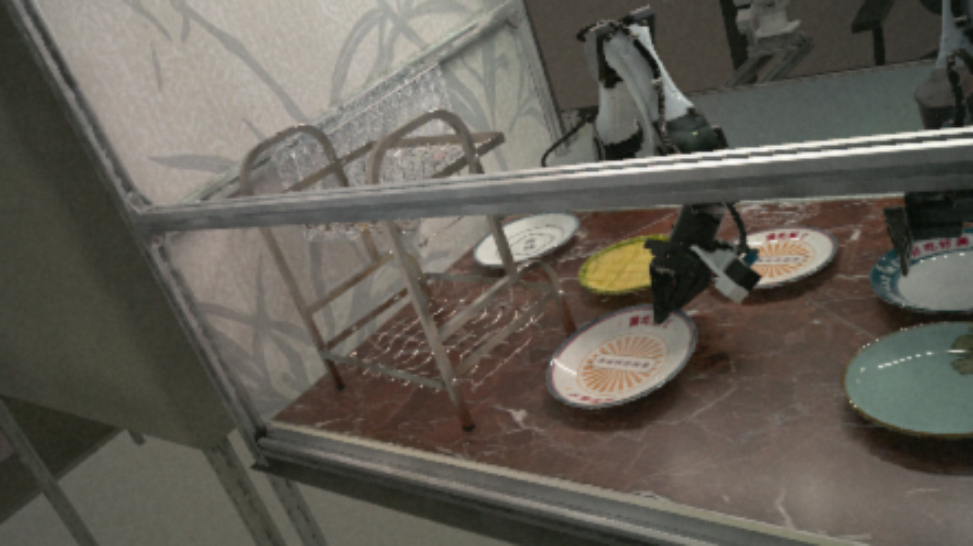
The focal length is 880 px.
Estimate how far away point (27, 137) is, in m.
1.311
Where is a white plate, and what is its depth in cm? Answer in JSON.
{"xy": [610, 357], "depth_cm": 118.2}
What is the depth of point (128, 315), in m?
1.438
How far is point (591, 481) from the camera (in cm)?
99.9
